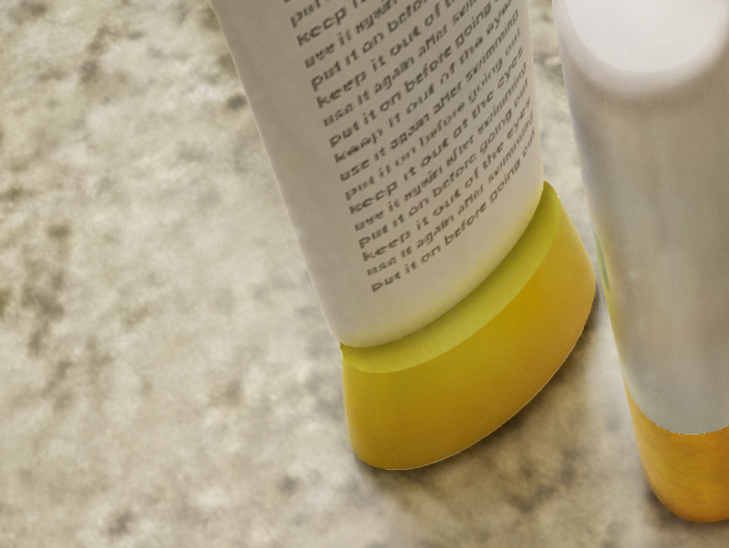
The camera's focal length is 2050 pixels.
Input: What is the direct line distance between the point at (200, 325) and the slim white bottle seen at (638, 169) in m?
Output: 0.143 m.
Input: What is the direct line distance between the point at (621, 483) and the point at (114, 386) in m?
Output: 0.097 m.
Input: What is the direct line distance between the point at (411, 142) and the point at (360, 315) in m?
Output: 0.037 m.
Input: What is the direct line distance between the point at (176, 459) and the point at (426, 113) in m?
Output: 0.096 m.
